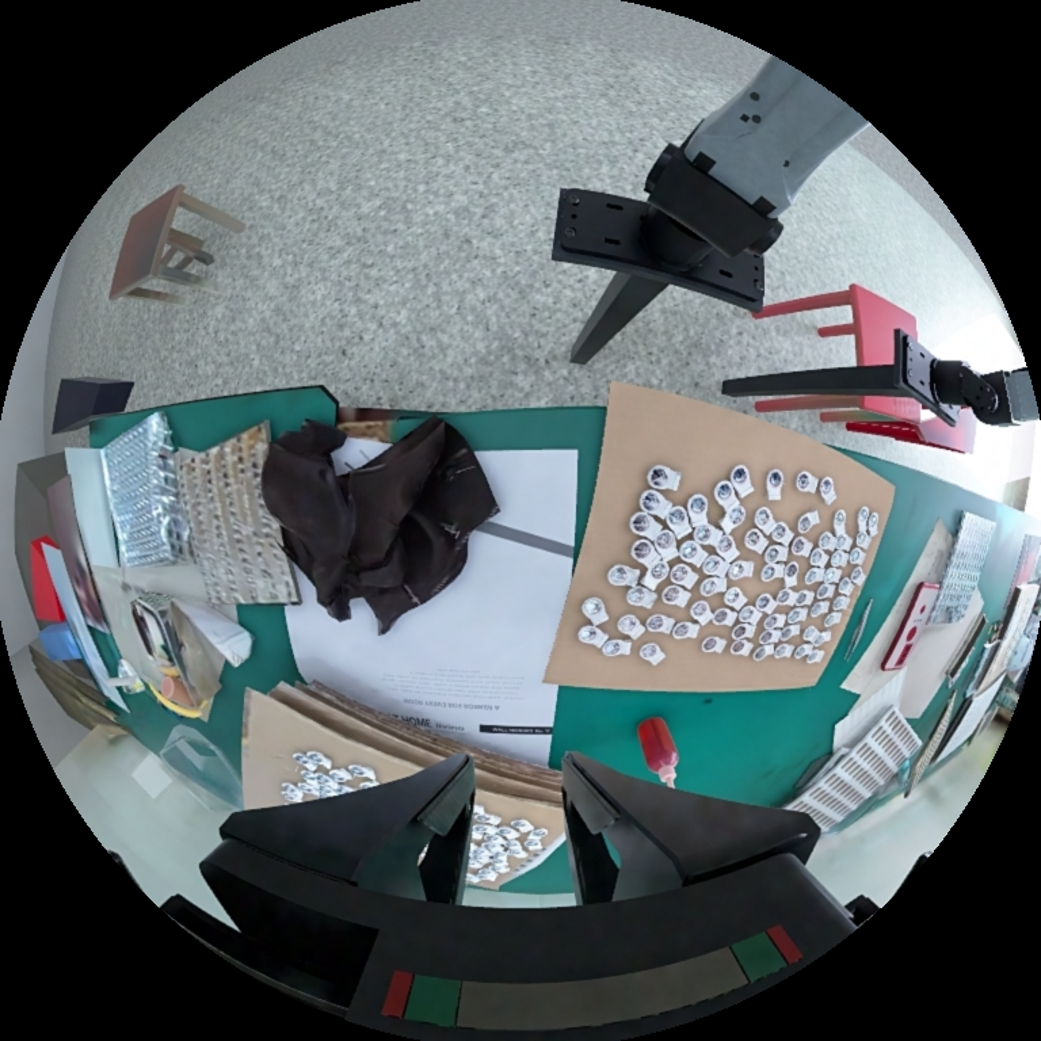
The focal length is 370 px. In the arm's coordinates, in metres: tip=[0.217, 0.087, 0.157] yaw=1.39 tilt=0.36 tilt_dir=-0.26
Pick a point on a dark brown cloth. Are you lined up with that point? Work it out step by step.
Dark brown cloth: pixel (388, 555)
Spot straight below the gripper: (528, 532)
Error right in the picture ≈ -0.131 m
Error up in the picture ≈ -0.021 m
Picture right, in the arm's axes = (cos(yaw), sin(yaw)) = (cos(1.39), sin(1.39)) = (0.180, 0.984)
Picture up, in the arm's axes = (-sin(yaw), cos(yaw)) = (-0.984, 0.180)
Move = error right × picture right + error up × picture up = -0.131 × (0.180, 0.984) + (-0.021) × (-0.984, 0.180) = (-0.003, -0.133) m
Target = tip + move = (0.217, 0.087) + (-0.003, -0.133) = (0.214, -0.046) m
Distance to move = √((-0.003)² + (-0.133)²) = 0.133 m
Lined up (within 0.02 m)? 0.133 ≥ 0.02, so no
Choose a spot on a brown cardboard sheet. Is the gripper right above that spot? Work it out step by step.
Brown cardboard sheet: pixel (689, 452)
Spot straight below the gripper: (528, 532)
Error right in the picture ≈ 0.143 m
Error up in the picture ≈ 0.076 m
Picture right, in the arm's axes = (cos(yaw), sin(yaw)) = (cos(1.39), sin(1.39)) = (0.180, 0.984)
Picture up, in the arm's axes = (-sin(yaw), cos(yaw)) = (-0.984, 0.180)
Move = error right × picture right + error up × picture up = 0.143 × (0.180, 0.984) + 0.076 × (-0.984, 0.180) = (-0.049, 0.154) m
Target = tip + move = (0.217, 0.087) + (-0.049, 0.154) = (0.168, 0.241) m
Distance to move = √((-0.049)² + 0.154²) = 0.162 m
Lined up (within 0.02 m)? 0.162 ≥ 0.02, so no
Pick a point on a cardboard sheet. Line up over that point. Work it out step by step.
Cardboard sheet: pixel (286, 727)
Spot straight below the gripper: (528, 532)
Error right in the picture ≈ -0.256 m
Error up in the picture ≈ -0.192 m
Picture right, in the arm's axes = (cos(yaw), sin(yaw)) = (cos(1.39), sin(1.39)) = (0.180, 0.984)
Picture up, in the arm's axes = (-sin(yaw), cos(yaw)) = (-0.984, 0.180)
Move = error right × picture right + error up × picture up = -0.256 × (0.180, 0.984) + (-0.192) × (-0.984, 0.180) = (0.143, -0.286) m
Target = tip + move = (0.217, 0.087) + (0.143, -0.286) = (0.360, -0.199) m
Distance to move = √(0.143² + (-0.286)²) = 0.320 m
Already lined up (within 0.02 m)? 0.320 ≥ 0.02, so no
